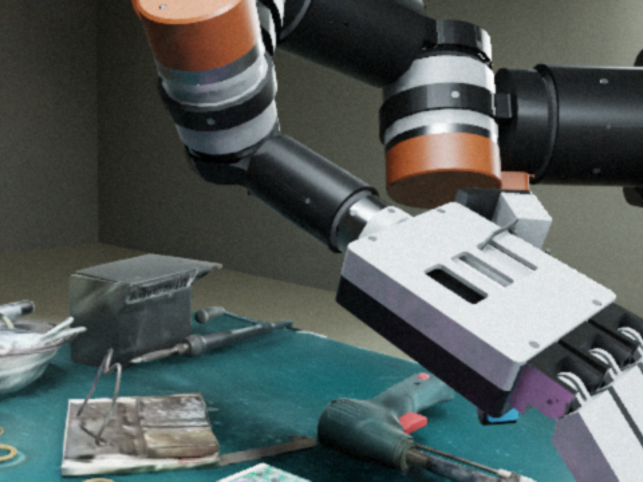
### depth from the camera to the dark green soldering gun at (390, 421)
64.7 cm

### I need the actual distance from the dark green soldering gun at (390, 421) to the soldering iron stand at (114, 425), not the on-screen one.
23.2 cm

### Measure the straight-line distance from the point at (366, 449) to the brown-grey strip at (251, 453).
9.4 cm

